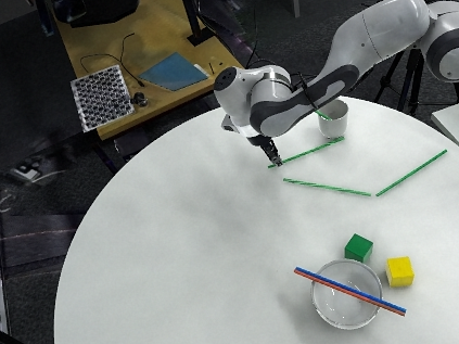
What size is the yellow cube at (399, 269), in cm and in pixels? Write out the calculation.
Actual size ≈ 6.7 cm
Opposite edges: (398, 257), (401, 286)
Size in pixels = √((401 − 398)² + (286 − 257)²) = 29 px
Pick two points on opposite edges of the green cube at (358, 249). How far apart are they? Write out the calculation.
Actual size ≈ 6.1 cm
Opposite edges: (347, 244), (370, 255)
Size in pixels = √((370 − 347)² + (255 − 244)²) = 25 px
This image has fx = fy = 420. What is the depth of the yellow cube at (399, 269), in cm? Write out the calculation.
Depth = focal length × actual size / size in pixels = 420 × 6.7 / 29 = 97.0 cm
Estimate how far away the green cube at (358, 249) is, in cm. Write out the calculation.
Depth = focal length × actual size / size in pixels = 420 × 6.1 / 25 = 102.5 cm
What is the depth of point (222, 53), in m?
1.668
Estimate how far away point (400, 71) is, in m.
2.519
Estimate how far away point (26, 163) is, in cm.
260.9
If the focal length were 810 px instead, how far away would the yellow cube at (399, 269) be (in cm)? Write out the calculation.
Depth = focal length × actual size / size in pixels = 810 × 6.7 / 29 = 187.1 cm
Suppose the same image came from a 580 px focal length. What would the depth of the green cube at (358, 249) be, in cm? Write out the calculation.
Depth = focal length × actual size / size in pixels = 580 × 6.1 / 25 = 141.5 cm
